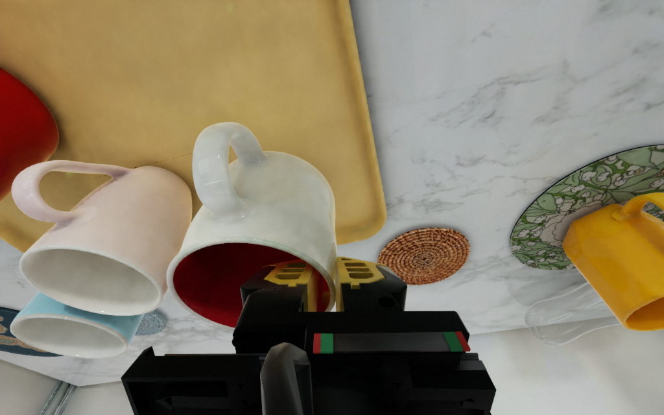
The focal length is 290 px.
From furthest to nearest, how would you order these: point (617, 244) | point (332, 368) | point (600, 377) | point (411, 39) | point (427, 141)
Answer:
point (600, 377), point (617, 244), point (427, 141), point (411, 39), point (332, 368)

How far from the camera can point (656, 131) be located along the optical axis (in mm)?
241

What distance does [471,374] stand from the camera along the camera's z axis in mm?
78

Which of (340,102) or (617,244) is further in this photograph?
(617,244)

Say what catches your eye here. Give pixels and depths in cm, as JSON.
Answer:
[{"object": "white cup", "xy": [242, 205], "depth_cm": 13.0}, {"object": "brown woven round coaster", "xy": [445, 247], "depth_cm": 33.1}]

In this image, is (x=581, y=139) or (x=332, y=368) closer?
(x=332, y=368)

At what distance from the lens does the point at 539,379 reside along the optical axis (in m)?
0.446

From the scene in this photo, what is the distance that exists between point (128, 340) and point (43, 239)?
12.6 cm

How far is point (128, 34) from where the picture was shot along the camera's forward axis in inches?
7.10

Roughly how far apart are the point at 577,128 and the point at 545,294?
0.930 ft

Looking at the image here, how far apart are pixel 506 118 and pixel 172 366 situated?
0.264 meters

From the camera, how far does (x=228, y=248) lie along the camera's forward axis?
19.7 cm

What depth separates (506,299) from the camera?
424mm

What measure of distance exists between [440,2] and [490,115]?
0.094 metres

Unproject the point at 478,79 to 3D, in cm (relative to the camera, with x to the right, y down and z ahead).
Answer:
(10.7, -9.3, 20.9)

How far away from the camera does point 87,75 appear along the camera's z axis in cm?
19.6

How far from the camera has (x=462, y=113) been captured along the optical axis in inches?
8.91

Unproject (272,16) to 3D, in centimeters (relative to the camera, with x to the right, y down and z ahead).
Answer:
(-3.7, -11.7, 17.6)
